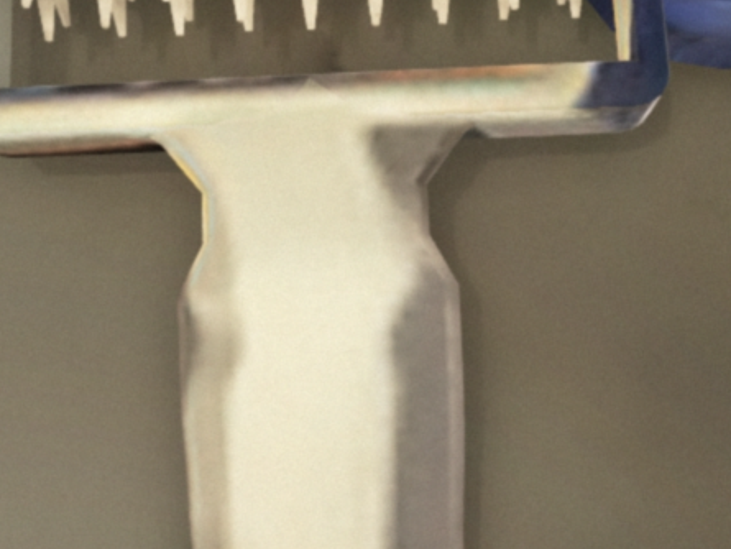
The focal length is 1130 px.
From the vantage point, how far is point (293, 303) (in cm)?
17.9

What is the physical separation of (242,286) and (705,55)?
10.0 cm

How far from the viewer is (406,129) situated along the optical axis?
0.186 m

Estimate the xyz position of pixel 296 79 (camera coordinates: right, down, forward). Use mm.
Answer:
(-11, -32, 187)

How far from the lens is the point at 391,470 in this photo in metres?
0.178

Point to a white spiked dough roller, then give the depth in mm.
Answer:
(312, 533), 177 mm

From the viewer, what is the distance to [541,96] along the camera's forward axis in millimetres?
186

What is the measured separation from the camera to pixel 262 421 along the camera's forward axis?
7.01 inches

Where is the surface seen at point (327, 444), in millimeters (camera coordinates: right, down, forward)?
(-6, 27, 177)

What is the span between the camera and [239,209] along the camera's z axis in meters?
0.183

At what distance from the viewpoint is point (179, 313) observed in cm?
18.6

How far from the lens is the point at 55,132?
0.187 metres

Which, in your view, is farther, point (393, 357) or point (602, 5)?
point (602, 5)

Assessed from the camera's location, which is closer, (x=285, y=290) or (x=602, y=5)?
(x=285, y=290)

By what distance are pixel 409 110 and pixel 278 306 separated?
0.039 metres

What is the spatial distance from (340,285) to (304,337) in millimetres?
10

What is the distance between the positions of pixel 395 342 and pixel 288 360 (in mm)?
17
